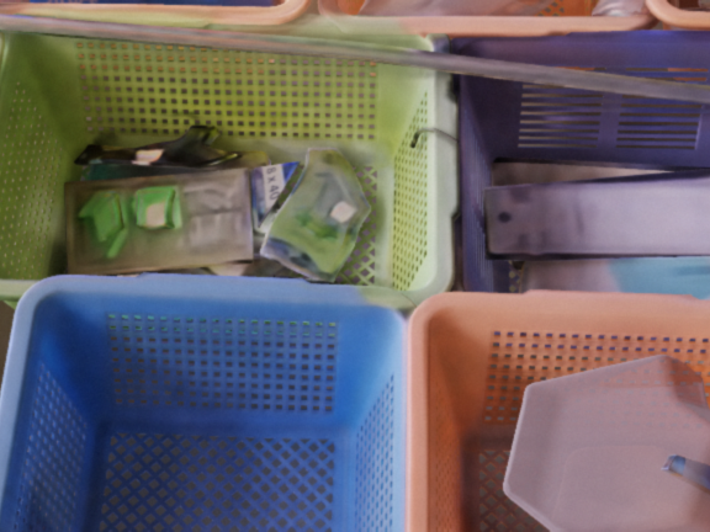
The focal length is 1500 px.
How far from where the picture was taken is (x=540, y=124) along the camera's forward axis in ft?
4.174

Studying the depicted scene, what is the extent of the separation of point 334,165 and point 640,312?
13.19 inches

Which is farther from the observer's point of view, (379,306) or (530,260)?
(530,260)

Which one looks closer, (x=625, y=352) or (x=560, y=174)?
(x=625, y=352)

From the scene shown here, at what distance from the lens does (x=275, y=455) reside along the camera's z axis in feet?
3.702

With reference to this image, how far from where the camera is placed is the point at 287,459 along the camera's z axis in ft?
3.696

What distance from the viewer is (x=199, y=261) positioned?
3.973 ft

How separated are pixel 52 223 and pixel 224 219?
0.144 m

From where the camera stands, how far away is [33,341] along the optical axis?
103.8 centimetres

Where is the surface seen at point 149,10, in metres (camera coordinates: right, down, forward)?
(-0.167, -0.209, 1.223)

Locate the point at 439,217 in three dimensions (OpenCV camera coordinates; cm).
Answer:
(6.3, -3.6, 111.0)

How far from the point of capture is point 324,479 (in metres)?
1.118

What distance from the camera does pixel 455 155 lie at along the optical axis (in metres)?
1.144

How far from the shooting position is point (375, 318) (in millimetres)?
1072

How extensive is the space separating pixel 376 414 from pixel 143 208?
291 millimetres

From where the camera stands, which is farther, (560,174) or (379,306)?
(560,174)

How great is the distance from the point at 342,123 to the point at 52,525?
1.435ft

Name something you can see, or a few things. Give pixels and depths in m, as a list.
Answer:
- flat rectangular case [697, 222]: 1.219 m
- long rod [354, 51]: 1.181 m
- blue mesh basket [52, 331]: 1.069 m
- dark blue basket [487, 99]: 1.255 m
- clear plastic bag [293, 233]: 1.224 m
